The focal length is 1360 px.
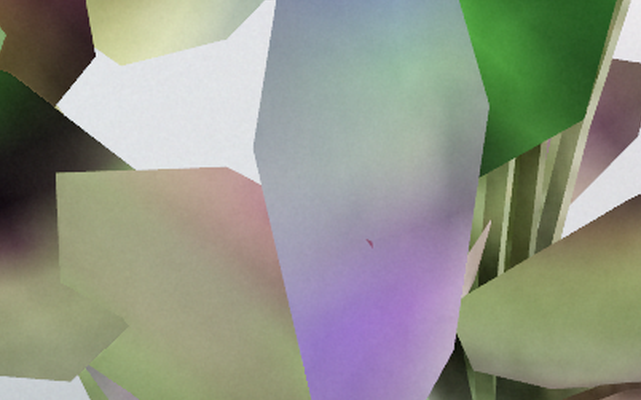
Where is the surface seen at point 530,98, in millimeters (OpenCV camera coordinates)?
(11, -5, 69)

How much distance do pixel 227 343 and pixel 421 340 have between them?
18mm

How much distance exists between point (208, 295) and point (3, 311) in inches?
0.49

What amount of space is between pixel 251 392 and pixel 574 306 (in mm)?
20

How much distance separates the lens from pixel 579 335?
7.4 cm

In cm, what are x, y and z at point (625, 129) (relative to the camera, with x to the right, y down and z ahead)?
(2.5, -0.6, 10.9)

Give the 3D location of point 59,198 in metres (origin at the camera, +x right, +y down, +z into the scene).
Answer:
(-0.013, 0.000, 0.071)

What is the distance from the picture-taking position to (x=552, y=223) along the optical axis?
96mm

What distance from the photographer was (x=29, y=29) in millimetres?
77

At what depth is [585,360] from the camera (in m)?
0.080

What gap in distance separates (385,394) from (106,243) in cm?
2.0

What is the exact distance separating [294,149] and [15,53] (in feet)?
0.102

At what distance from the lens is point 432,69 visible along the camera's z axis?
2.37 inches

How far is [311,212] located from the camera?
5.4 centimetres

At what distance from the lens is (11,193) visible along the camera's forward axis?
7.5 cm

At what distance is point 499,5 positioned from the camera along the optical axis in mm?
67

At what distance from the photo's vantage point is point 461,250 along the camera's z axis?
64 mm
